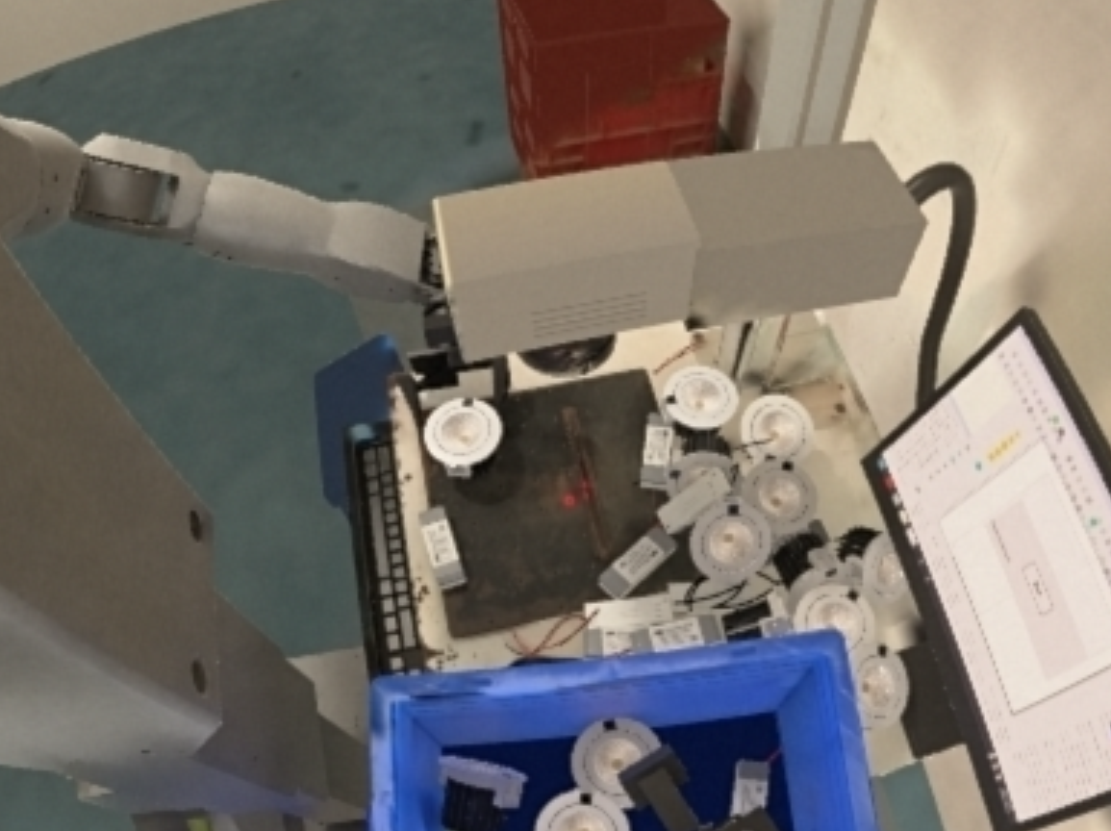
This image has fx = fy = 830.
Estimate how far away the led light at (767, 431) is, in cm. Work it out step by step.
Actual size ≈ 8.4 cm
Endpoints: (742, 431), (813, 431)
Size in the image = 813 − 742 = 71 px
Distance = focal length × actual size / size in the image = 830 × 8.4 / 71 = 98.2 cm
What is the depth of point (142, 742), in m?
0.529
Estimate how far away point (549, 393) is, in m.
1.032
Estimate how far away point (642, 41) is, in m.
1.871
